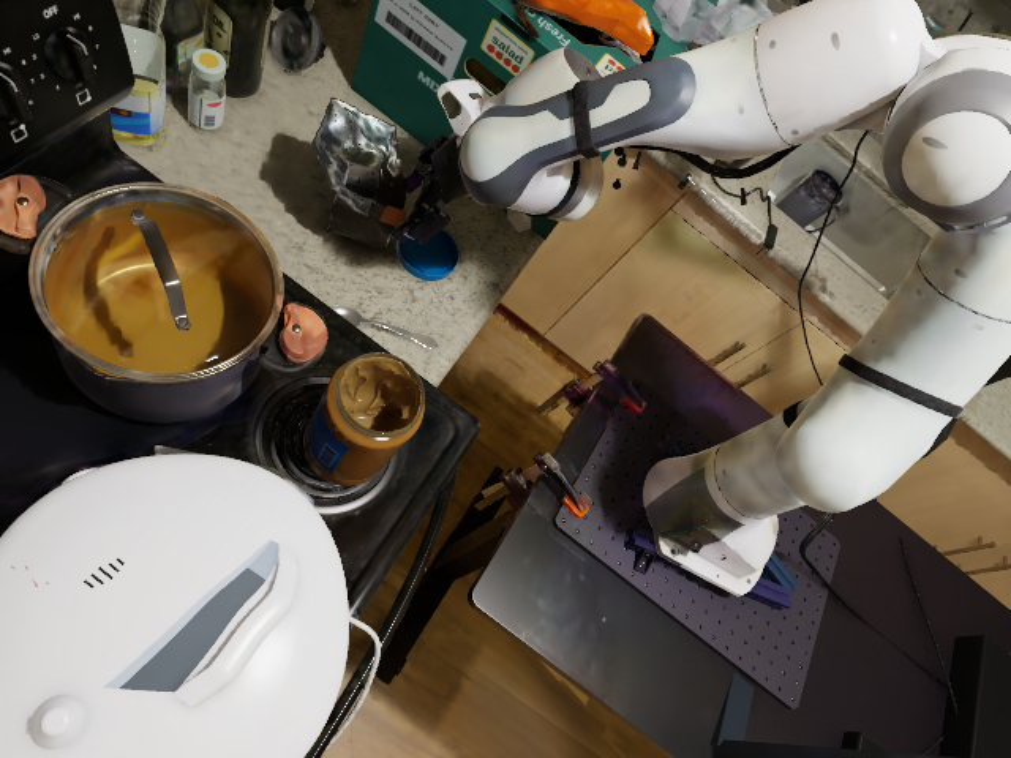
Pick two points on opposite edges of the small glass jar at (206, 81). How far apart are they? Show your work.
Physical size ~ 12.0 cm
Opposite edges: (206, 49), (206, 134)
Size in the image = 134 - 49 = 85 px
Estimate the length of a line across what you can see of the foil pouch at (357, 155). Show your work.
Physical size ~ 20.6 cm
Opposite edges: (349, 104), (373, 247)
Size in the image = sqrt((373 - 349)**2 + (247 - 104)**2) = 145 px
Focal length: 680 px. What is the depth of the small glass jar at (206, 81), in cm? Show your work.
Distance = focal length * physical size / size in the image = 680 * 12.0 / 85 = 96.0 cm
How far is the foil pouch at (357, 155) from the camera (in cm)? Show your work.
Distance = focal length * physical size / size in the image = 680 * 20.6 / 145 = 96.6 cm
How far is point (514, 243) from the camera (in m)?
1.143
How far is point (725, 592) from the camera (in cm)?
102.8
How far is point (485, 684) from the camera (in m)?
1.700
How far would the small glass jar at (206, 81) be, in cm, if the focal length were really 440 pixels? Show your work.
Distance = focal length * physical size / size in the image = 440 * 12.0 / 85 = 62.1 cm
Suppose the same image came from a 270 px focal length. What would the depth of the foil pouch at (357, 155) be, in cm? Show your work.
Distance = focal length * physical size / size in the image = 270 * 20.6 / 145 = 38.4 cm
